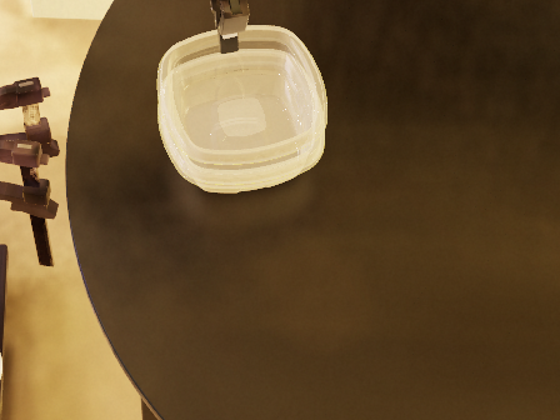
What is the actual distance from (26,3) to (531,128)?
4.356ft

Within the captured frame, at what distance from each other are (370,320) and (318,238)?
113mm

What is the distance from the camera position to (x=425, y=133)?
163.8 centimetres

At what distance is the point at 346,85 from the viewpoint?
1670mm

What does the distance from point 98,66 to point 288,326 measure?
15.81 inches

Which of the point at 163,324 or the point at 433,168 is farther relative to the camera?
the point at 433,168

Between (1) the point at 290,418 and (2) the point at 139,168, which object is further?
(2) the point at 139,168

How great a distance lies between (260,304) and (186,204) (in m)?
0.15

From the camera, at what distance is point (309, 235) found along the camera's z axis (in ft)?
5.11

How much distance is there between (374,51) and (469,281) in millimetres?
323

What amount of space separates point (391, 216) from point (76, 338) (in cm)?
89.6

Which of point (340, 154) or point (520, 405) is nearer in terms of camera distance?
point (520, 405)

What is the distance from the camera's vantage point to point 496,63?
5.569 feet

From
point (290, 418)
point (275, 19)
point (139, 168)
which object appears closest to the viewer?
point (290, 418)

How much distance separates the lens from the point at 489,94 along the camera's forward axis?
1.67m

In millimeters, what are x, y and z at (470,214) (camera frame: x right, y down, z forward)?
(210, 5, 1581)

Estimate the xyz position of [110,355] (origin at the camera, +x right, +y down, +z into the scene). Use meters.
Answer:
(-0.272, 0.234, 2.308)

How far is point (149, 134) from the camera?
1.62 meters

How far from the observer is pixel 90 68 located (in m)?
1.67

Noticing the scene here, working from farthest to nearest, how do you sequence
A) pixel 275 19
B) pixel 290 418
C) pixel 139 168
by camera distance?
pixel 275 19
pixel 139 168
pixel 290 418

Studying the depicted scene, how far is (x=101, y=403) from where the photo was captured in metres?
2.26

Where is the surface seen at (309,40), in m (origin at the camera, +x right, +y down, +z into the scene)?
(0.035, -0.201, 1.704)

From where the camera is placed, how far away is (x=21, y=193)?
166.8cm
